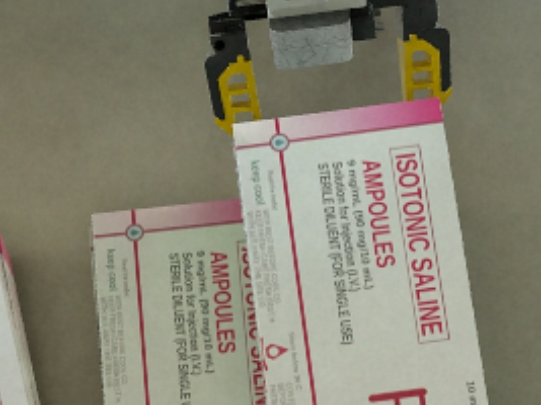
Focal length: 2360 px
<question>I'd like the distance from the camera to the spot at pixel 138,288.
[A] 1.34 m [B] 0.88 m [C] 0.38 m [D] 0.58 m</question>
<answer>[A] 1.34 m</answer>
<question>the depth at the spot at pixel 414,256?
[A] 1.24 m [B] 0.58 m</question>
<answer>[A] 1.24 m</answer>
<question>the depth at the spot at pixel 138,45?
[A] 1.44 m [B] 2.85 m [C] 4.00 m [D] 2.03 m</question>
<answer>[A] 1.44 m</answer>
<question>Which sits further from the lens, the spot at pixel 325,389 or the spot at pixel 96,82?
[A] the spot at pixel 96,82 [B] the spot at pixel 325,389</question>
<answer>[A] the spot at pixel 96,82</answer>
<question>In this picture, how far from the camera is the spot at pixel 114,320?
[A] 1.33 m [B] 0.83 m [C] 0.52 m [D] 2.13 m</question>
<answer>[A] 1.33 m</answer>
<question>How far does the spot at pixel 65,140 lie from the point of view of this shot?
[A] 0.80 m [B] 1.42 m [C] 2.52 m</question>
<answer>[B] 1.42 m</answer>
